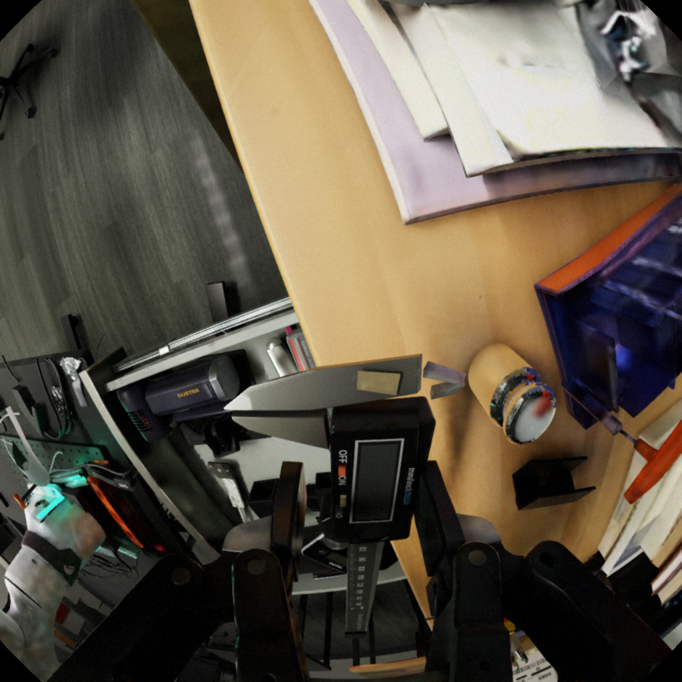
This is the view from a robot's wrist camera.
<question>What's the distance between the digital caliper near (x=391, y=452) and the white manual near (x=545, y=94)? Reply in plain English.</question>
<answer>distance from the digital caliper near (x=391, y=452) to the white manual near (x=545, y=94) is roughly 14.3 cm</answer>
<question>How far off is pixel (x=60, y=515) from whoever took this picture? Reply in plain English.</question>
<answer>Pixel (x=60, y=515) lies at roughly 33.8 cm from the camera.</answer>
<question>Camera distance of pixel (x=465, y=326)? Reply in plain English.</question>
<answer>The camera is separated from pixel (x=465, y=326) by 19.0 cm.</answer>
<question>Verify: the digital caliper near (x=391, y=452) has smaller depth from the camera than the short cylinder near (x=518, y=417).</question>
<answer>yes</answer>
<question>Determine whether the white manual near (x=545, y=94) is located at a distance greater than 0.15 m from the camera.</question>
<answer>no</answer>
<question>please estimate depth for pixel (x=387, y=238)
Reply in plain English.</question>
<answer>The camera is separated from pixel (x=387, y=238) by 17.3 cm.</answer>
